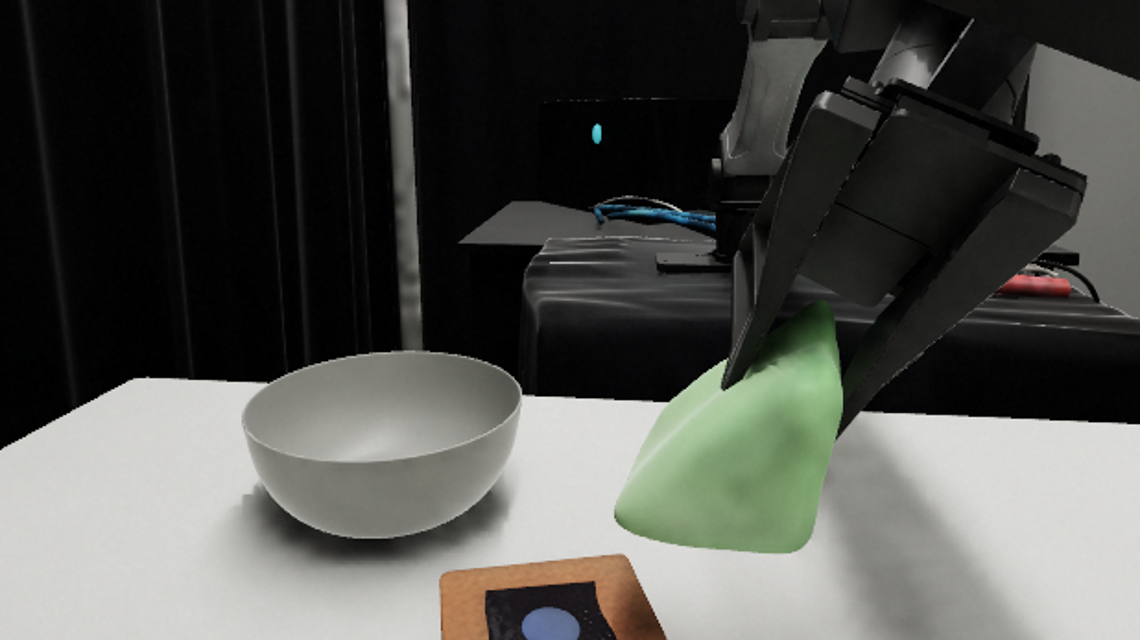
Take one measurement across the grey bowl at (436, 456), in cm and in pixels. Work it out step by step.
Actual span ≈ 14.9 cm
Opposite edges: (247, 445), (514, 445)
Span in the image = 514 - 247 = 267 px
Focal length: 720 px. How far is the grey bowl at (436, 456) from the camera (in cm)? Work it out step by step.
Depth = focal length × actual span / span in the image = 720 × 14.9 / 267 = 40.2 cm
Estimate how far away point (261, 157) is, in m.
1.284
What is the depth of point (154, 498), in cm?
46.5
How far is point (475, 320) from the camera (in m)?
1.602
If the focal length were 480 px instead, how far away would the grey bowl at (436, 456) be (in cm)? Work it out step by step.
Depth = focal length × actual span / span in the image = 480 × 14.9 / 267 = 26.8 cm
